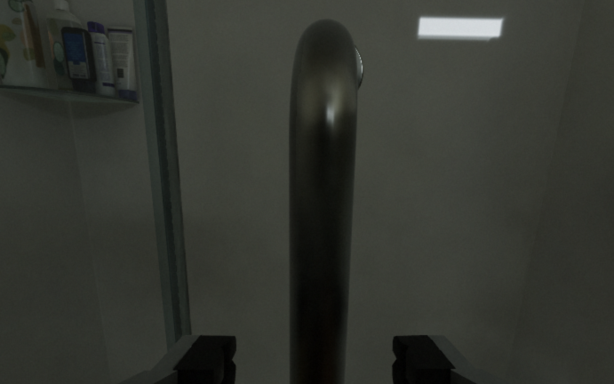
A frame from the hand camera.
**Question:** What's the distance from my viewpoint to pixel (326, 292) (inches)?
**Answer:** Estimated at 3 inches.

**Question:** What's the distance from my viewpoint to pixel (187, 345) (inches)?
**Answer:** I'd estimate 3 inches.

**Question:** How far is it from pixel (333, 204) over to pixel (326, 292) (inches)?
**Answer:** 1 inch or so.

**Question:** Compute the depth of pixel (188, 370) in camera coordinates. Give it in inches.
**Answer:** Looks like 2 inches.

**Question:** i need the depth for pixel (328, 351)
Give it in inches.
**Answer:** Pixel (328, 351) sits about 3 inches away.

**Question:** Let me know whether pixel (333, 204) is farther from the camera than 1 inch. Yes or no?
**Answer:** Yes.

